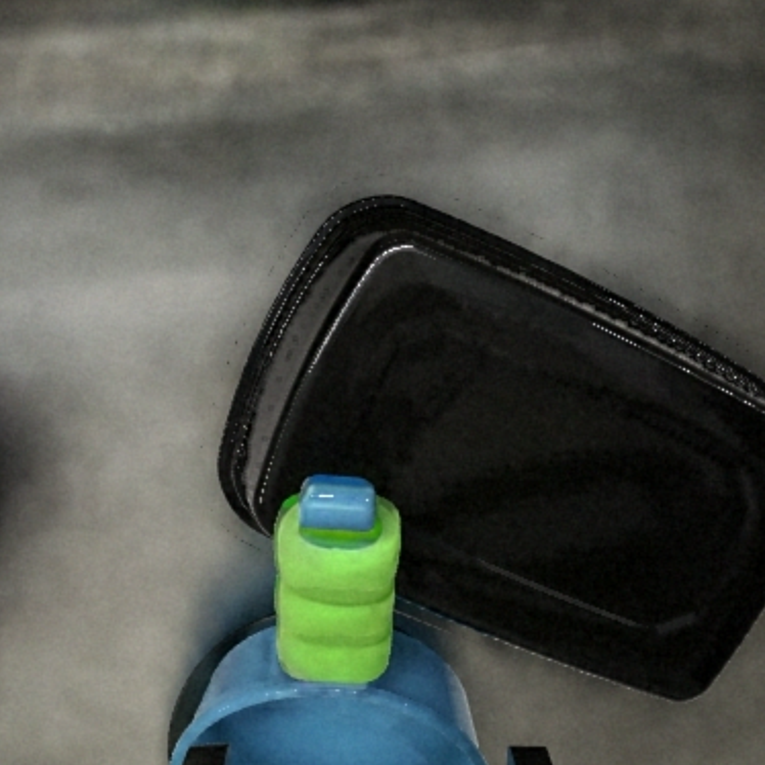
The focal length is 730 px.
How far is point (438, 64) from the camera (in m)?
0.256
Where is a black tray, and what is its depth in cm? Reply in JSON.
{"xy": [588, 420], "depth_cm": 23.6}
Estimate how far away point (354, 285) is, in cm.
22.1
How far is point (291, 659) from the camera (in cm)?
21.7
